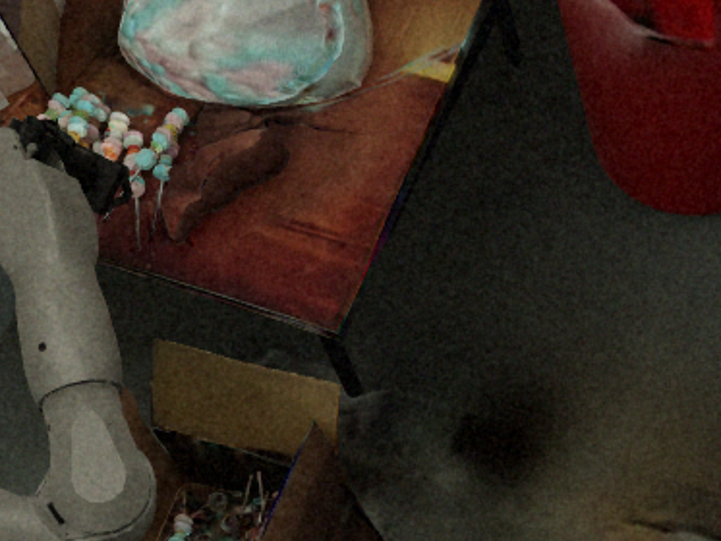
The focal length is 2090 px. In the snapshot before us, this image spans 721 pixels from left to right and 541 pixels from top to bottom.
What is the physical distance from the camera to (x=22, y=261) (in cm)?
231.4

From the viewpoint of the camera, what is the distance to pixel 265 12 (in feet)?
8.740

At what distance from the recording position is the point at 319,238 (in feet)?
8.608

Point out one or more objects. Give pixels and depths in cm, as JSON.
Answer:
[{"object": "candy skewer", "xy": [174, 120], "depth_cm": 270.5}, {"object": "brown cloth", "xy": [225, 151], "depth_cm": 262.9}]

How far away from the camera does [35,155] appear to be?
7.825ft

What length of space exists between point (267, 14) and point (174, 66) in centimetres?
14.2

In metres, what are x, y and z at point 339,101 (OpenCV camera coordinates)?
(-0.028, -0.220, 2.722)

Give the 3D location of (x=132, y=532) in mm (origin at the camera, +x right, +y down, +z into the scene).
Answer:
(-241, 277, 2201)

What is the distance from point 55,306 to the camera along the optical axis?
7.454 feet

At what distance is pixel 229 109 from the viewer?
8.895 feet

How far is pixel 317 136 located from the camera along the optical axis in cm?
270.2

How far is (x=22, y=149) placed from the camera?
2.356 metres

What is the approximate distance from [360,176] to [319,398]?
0.331 metres

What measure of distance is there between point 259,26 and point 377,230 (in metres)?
0.308

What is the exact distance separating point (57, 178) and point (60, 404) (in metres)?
0.280
